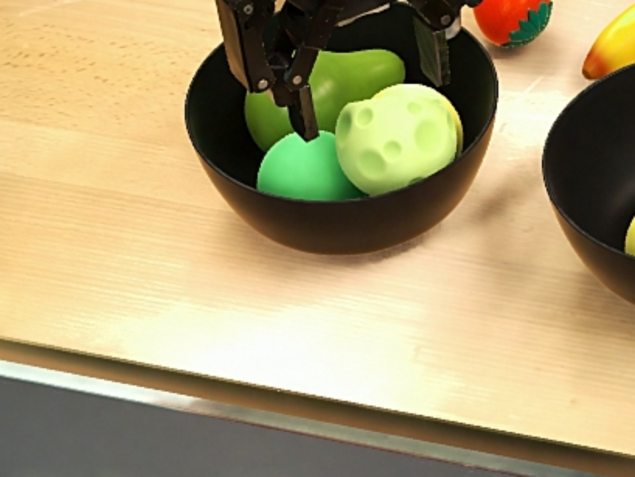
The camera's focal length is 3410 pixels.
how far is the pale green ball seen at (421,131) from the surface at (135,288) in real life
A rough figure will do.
Approx. 18 cm.

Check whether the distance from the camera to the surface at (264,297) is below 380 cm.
Yes.

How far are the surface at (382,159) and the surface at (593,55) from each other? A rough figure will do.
Approx. 19 cm.

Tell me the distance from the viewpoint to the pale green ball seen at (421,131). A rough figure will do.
Approx. 179 cm.

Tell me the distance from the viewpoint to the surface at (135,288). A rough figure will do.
Approx. 185 cm.

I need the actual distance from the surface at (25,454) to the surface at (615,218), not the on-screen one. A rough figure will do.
Approx. 35 cm.

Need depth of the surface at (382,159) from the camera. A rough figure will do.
Approx. 179 cm.

